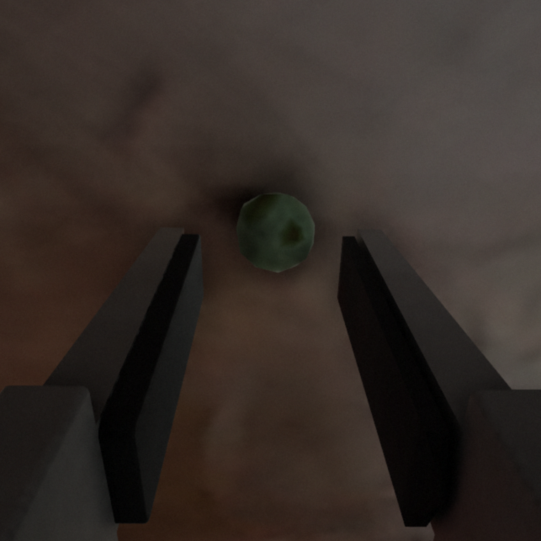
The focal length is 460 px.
Input: If you measured straight from the small round green ball at pixel [287, 243] to pixel [306, 236] with a ruler, what would you get?
Output: 0.4 cm
Input: What's nearer the camera in this picture, pixel [66, 437] or pixel [310, 231]?
Output: pixel [66, 437]
Input: How far away from the viewer does the small round green ball at pixel [287, 243] sit?
Output: 7.3 cm
Input: How far does the camera sit from pixel [306, 236]?
Output: 7.5 cm
Input: Kindly provide the distance between pixel [194, 280] and pixel [310, 231].
Output: 2.1 cm
Input: what is distance of pixel [194, 280] to the camera
Output: 7.2 cm
Input: Distance from pixel [172, 282] to pixel [178, 241]?
Output: 1.4 cm
